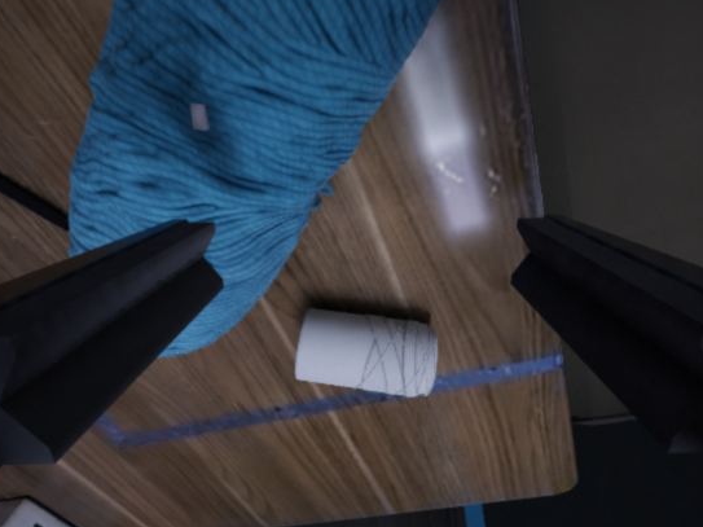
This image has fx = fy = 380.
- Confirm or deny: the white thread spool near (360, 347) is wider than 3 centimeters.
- Yes
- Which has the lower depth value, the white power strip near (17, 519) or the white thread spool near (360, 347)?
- The white thread spool
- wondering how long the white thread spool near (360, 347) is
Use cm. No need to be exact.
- Approx. 10 centimeters
